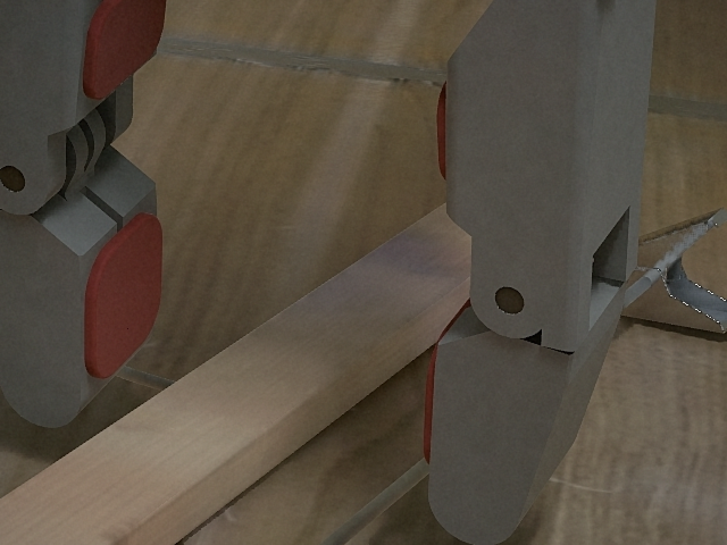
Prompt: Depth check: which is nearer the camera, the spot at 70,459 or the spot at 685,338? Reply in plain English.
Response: The spot at 70,459 sits closer.

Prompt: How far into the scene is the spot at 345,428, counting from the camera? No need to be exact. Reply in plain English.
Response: Its depth is about 66 cm.

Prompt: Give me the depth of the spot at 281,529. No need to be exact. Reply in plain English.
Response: Approximately 60 cm.

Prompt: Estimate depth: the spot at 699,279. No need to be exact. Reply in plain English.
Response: Close to 78 cm.

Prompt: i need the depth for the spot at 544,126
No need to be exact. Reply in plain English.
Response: It's roughly 53 cm from the lens.

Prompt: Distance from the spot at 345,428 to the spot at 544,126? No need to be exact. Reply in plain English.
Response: The distance is about 15 cm.

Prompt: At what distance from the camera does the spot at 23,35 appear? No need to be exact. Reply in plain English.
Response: Roughly 57 cm from the viewpoint.

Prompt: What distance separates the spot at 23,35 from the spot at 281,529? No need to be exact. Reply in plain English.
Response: Approximately 11 cm.

